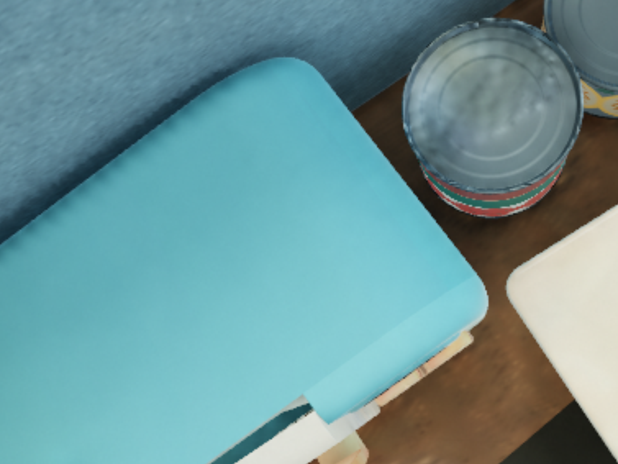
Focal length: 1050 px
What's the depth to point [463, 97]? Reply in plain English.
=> Point [463, 97] has a depth from the camera of 0.38 m.
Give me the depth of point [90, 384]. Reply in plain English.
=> Along the camera's viewing axis, point [90, 384] is 0.31 m out.
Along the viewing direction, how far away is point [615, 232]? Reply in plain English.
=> The camera sees point [615, 232] at a depth of 0.34 m.
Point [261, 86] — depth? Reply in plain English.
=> Point [261, 86] sits 0.32 m from the camera.
